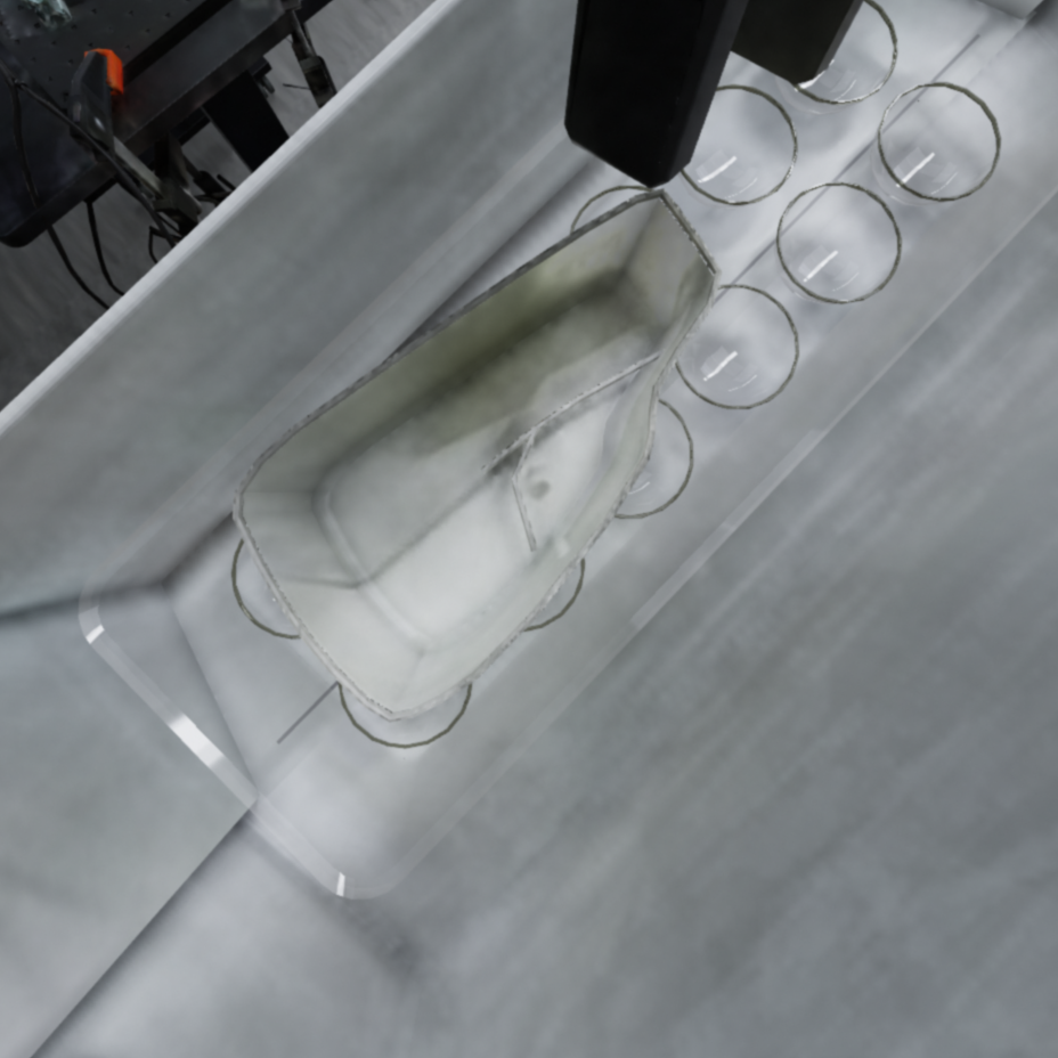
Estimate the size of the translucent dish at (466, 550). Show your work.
Actual size ≈ 13.2 cm
Opposite edges: (289, 620), (695, 333)
Apparent size = √((695 − 289)² + (620 − 333)²) = 497 px
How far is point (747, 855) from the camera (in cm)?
9.7
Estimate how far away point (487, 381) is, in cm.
13.7
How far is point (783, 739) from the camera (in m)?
0.112
